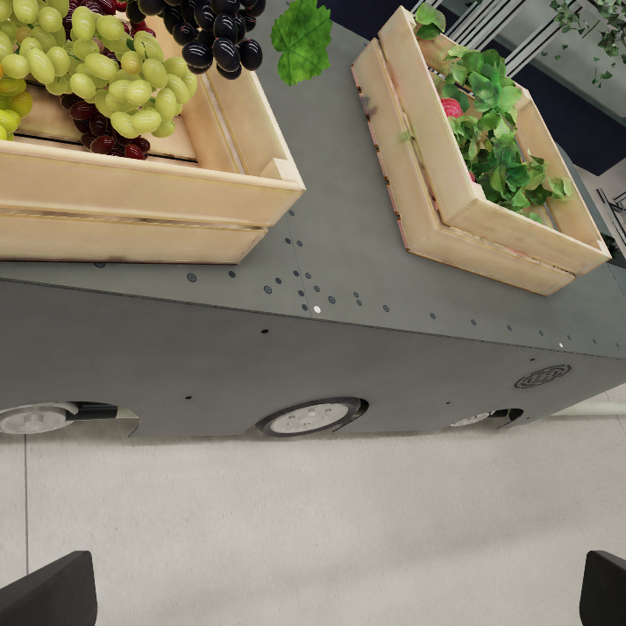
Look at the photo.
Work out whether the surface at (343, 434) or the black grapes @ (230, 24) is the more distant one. the surface at (343, 434)
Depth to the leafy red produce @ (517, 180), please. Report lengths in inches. approximately 33.2 inches
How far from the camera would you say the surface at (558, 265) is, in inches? approximately 40.7 inches
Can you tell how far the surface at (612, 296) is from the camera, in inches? approximately 53.5 inches
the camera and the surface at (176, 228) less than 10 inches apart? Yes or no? no
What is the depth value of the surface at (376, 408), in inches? approximately 44.4 inches
